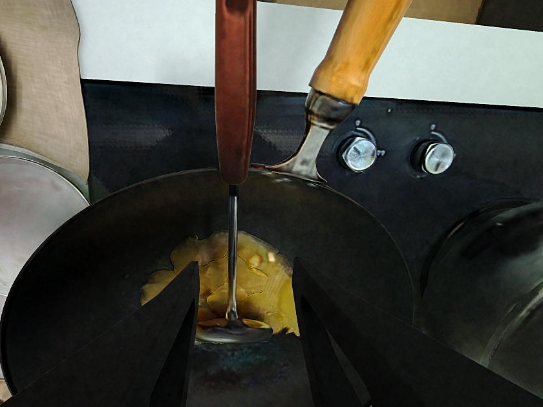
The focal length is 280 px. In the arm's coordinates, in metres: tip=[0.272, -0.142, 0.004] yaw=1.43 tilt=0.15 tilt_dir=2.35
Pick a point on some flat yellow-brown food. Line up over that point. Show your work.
Flat yellow-brown food: at (247, 245)
Where the gripper would land: (230, 203)
Error right in the picture ≈ 0.025 m
Error up in the picture ≈ -0.084 m
Picture right, in the arm's axes = (cos(yaw), sin(yaw)) = (cos(1.43), sin(1.43)) = (0.140, 0.990)
Picture up, in the arm's axes = (-sin(yaw), cos(yaw)) = (-0.990, 0.140)
Move = error right × picture right + error up × picture up = 0.025 × (0.140, 0.990) + (-0.084) × (-0.990, 0.140) = (0.087, 0.013) m
Target = tip + move = (0.272, -0.142) + (0.087, 0.013) = (0.359, -0.129) m
Distance to move = √(0.087² + 0.013²) = 0.088 m
Lined up before the move (within 0.02 m)? 0.088 ≥ 0.02, so no
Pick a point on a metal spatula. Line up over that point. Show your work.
Metal spatula: at (240, 66)
Where the gripper would land: (230, 203)
Error right in the picture ≈ 0.002 m
Error up in the picture ≈ 0.082 m
Picture right, in the arm's axes = (cos(yaw), sin(yaw)) = (cos(1.43), sin(1.43)) = (0.140, 0.990)
Picture up, in the arm's axes = (-sin(yaw), cos(yaw)) = (-0.990, 0.140)
Move = error right × picture right + error up × picture up = 0.002 × (0.140, 0.990) + 0.082 × (-0.990, 0.140) = (-0.081, 0.013) m
Target = tip + move = (0.272, -0.142) + (-0.081, 0.013) = (0.191, -0.129) m
Distance to move = √((-0.081)² + 0.013²) = 0.082 m
Lined up before the move (within 0.02 m)? 0.082 ≥ 0.02, so no
